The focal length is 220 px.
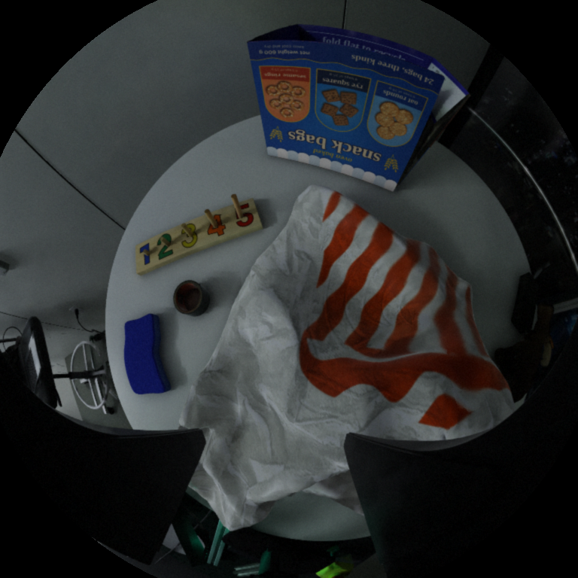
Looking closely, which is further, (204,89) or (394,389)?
(204,89)

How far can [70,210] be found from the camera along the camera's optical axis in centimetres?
46.1

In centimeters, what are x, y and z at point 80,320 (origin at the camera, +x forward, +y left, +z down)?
(102.1, 144.7, 21.7)

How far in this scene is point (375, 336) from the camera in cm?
21.7

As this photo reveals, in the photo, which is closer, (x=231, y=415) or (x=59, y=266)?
(x=231, y=415)

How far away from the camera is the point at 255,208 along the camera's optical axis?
0.31 m

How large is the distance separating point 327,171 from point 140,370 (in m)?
0.44

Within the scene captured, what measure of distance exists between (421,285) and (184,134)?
0.75 metres

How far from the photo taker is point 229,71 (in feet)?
1.26

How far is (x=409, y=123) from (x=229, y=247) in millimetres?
315

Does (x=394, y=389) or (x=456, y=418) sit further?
(x=394, y=389)

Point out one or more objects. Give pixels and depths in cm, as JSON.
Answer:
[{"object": "wooden peg toy", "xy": [202, 235], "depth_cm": 30.3}, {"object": "whiteboard eraser", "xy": [524, 307], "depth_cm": 24.3}, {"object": "blue block", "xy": [147, 366], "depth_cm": 25.1}]

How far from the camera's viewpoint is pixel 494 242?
310 mm

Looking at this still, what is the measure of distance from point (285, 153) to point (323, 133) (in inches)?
3.48

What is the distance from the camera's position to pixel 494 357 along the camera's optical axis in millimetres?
250

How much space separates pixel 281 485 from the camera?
0.380ft

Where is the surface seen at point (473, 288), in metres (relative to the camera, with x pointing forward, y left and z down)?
(0.287, -0.323, -0.001)

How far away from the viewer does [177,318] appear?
0.29 metres
